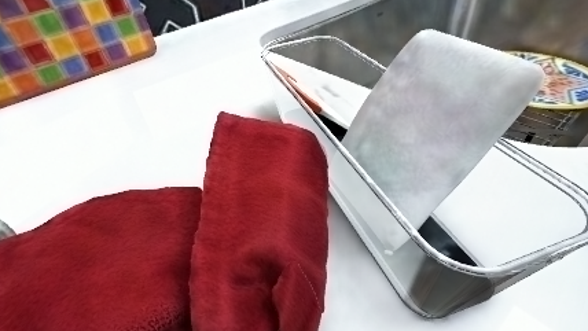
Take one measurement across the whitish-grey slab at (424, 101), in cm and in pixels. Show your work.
Real size ≈ 6.8 cm
Edge pixels: (386, 68), (486, 154)
Size in the image = √((486 - 386)² + (154 - 68)²) = 132 px
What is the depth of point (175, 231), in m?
0.17
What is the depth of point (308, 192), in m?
0.16
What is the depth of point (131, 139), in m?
0.29
